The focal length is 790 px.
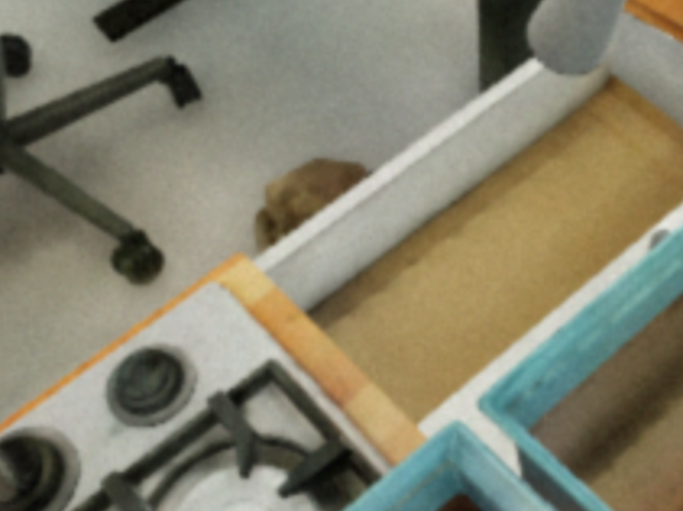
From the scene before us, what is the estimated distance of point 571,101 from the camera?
1.996 ft

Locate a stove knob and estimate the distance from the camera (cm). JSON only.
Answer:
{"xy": [24, 493], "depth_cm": 38.4}

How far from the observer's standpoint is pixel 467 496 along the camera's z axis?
23.4cm

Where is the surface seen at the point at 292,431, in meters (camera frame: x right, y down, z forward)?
(-0.024, 0.091, 0.395)

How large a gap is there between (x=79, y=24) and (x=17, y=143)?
17.03 inches

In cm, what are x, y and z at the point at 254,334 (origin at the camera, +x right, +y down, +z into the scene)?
(-4.7, 4.6, 43.5)

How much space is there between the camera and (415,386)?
0.514m

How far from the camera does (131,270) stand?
3.868 feet

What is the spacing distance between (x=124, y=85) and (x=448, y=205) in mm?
926

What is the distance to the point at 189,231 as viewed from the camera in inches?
50.30

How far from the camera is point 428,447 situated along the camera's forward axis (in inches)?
8.72

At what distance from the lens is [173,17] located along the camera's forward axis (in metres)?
1.612

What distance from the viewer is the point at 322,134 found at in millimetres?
1356

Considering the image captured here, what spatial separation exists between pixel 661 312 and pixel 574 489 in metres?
0.082

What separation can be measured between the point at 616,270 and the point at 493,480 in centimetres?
25.2
